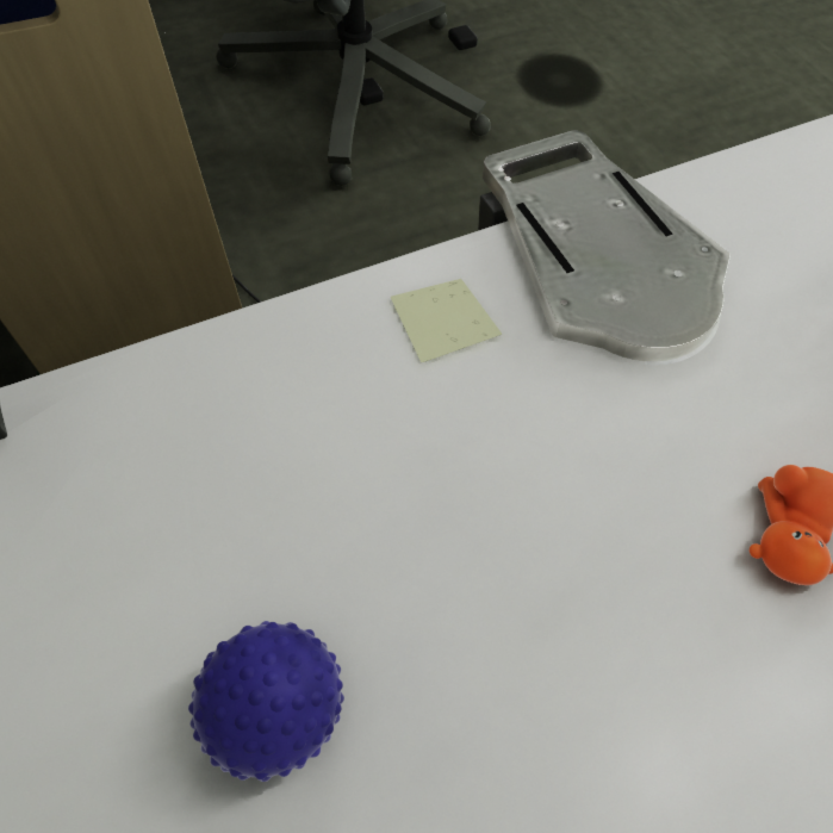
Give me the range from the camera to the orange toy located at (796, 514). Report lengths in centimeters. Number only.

57.1

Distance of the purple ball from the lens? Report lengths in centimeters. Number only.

42.0

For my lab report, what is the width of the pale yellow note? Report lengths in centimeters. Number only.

7.3

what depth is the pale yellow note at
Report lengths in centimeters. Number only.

67.8

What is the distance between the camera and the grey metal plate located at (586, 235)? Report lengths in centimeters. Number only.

72.6

